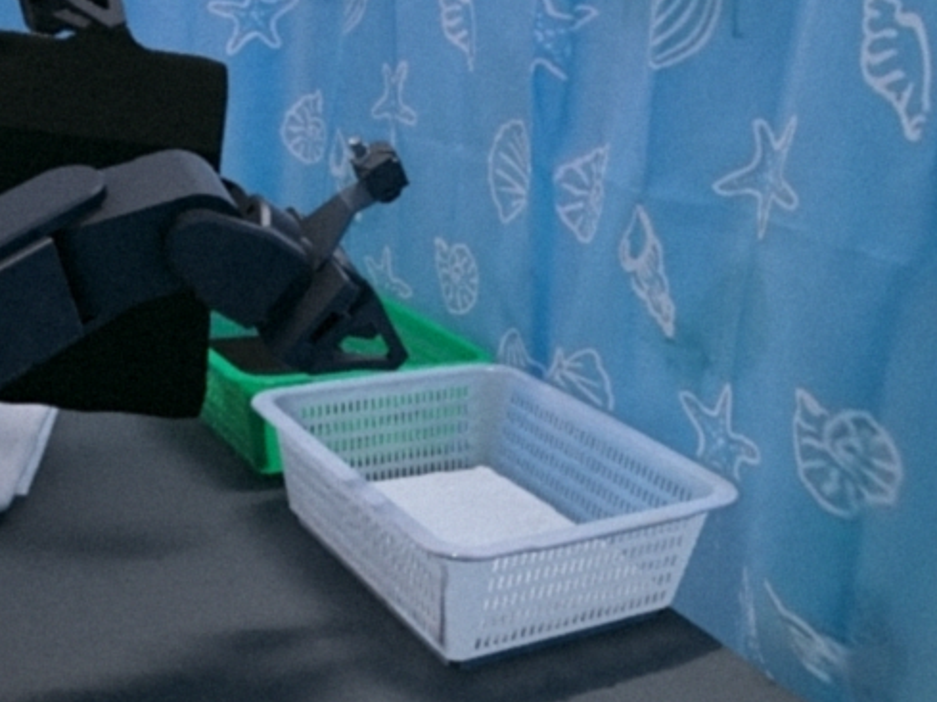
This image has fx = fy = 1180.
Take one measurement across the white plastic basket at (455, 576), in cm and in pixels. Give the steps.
Physical span ≈ 36.7 cm
Opposite edges: (258, 394), (657, 610)
Apparent span = √((657 − 258)² + (610 − 394)²) = 454 px
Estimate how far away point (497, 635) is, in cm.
80.3
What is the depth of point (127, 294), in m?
0.65
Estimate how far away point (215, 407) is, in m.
1.14
